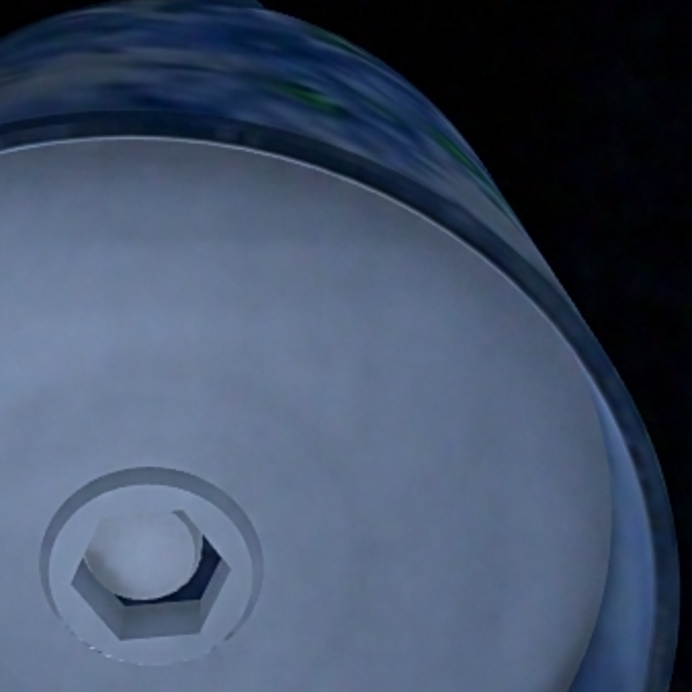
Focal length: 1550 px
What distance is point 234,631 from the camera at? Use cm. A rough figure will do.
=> 14 cm
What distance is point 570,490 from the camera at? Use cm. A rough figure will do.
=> 14 cm
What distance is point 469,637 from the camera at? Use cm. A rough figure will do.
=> 15 cm
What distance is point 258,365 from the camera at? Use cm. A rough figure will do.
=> 13 cm
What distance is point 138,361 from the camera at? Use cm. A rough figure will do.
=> 13 cm
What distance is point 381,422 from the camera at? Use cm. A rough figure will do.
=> 14 cm
